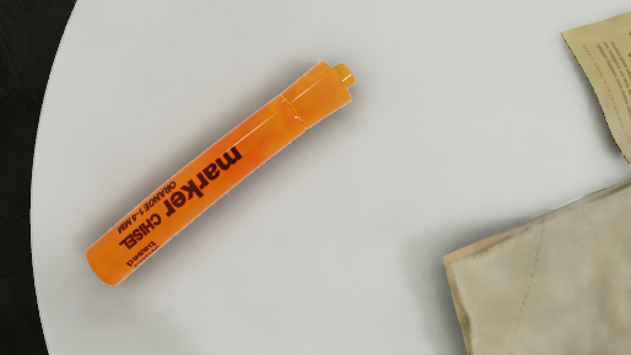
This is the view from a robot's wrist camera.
- Does the orange marker at (150, 232) measure wider than 2.7 cm across? Answer yes or no.
- no
